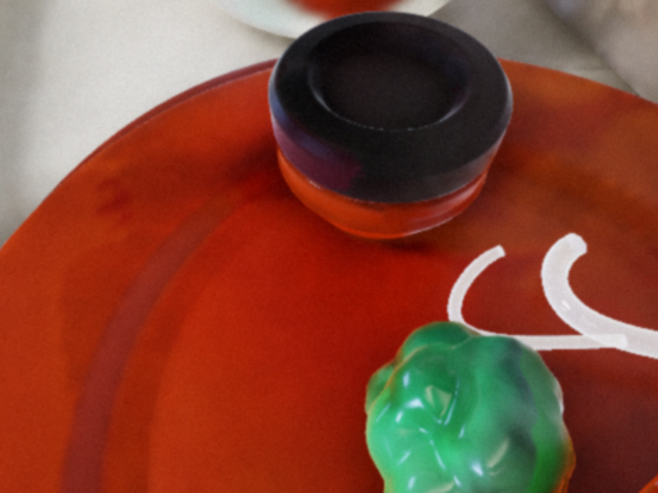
| the small red pot at (x=401, y=221) camera range (centimeters) | 14.1 |
| pixel (x=322, y=356) camera range (centimeters) | 14.6 |
| the toy broccoli at (x=450, y=467) camera range (centimeters) | 8.9 |
| pixel (x=396, y=300) camera range (centimeters) | 15.5 |
| the black lid at (x=398, y=105) camera range (centimeters) | 13.9 |
